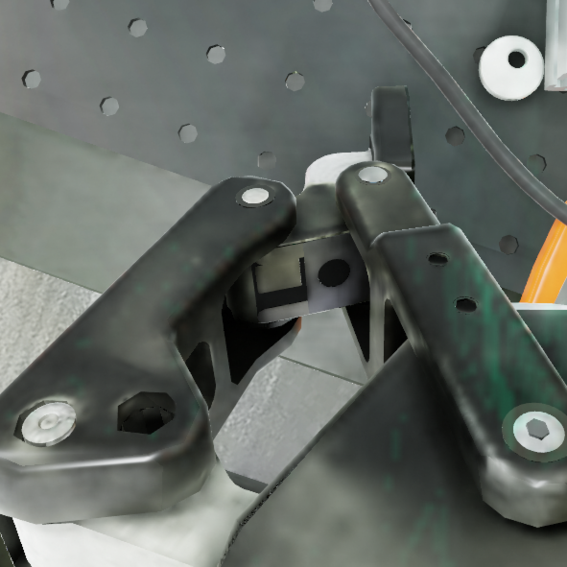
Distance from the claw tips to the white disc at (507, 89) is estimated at 0.06m.
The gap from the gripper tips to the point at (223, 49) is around 0.10m.
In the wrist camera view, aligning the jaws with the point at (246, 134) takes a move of 0.06m left and 0.03m down.
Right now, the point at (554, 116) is 0.07m from the gripper tips.
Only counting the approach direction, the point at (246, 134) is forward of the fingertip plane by 0.05m.
